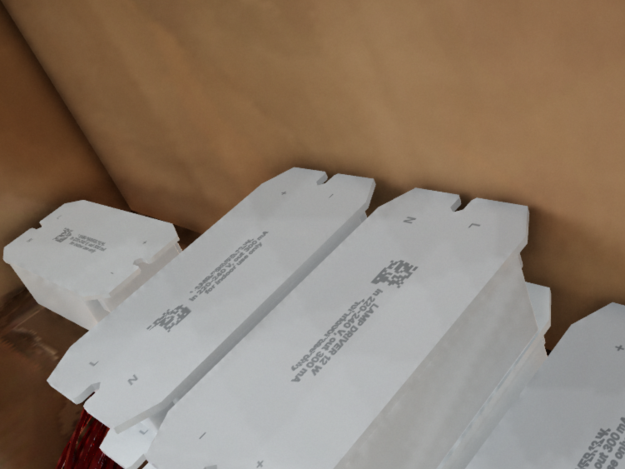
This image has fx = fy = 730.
### Ranking the spot at pixel (301, 391) and the spot at pixel (605, 291) by distance from the camera, which comes out farther?
The spot at pixel (605, 291)

### Ranking the white component near (382, 325) and the spot at pixel (128, 316) by distance from the camera, which comes out farther?
The spot at pixel (128, 316)

### Ranking the spot at pixel (103, 42) and the spot at pixel (533, 325) by distance from the camera, which comes out farther?
The spot at pixel (103, 42)

### i need the depth for the spot at pixel (354, 47)
[cm]
15.7 centimetres

### The spot at pixel (472, 275): less than 30 centimetres from camera? Answer yes or no.
Yes

### Based on this photo, what's the distance between the spot at pixel (128, 316) and the white component near (382, 325), in cm?
6.6 centimetres

